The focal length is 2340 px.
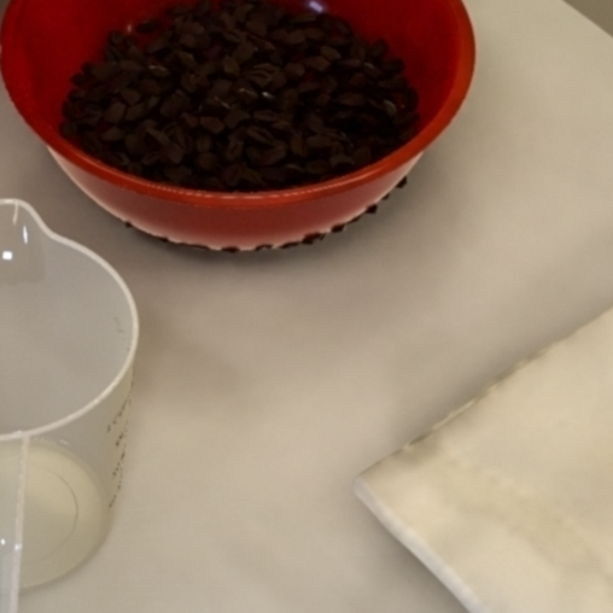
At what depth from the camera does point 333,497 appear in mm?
734

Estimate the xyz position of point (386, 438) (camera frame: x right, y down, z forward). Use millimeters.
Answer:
(26, 42, 751)

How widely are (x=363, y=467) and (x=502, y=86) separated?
0.191 meters

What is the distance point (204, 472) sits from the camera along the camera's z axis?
73.9 centimetres

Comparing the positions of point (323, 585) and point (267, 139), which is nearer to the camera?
point (323, 585)

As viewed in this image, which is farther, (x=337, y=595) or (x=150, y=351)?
(x=150, y=351)

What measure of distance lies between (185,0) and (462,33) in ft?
0.384

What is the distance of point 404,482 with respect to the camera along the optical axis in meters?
0.696

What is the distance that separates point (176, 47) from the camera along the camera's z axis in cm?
85.0

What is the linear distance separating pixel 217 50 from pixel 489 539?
238 millimetres

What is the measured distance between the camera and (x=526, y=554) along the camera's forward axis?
0.684m

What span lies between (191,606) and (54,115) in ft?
0.667

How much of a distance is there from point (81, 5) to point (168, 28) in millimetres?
38

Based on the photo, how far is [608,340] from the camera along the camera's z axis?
2.428ft

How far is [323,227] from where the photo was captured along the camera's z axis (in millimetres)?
780

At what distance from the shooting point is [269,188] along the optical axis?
0.799 m

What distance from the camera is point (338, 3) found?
858mm

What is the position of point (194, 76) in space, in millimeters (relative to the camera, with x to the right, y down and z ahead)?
(-40, -82, 833)

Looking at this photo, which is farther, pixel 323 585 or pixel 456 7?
pixel 456 7

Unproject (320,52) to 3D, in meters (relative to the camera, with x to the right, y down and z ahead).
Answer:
(0.005, -0.093, 0.859)

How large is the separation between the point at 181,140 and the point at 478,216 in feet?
0.351
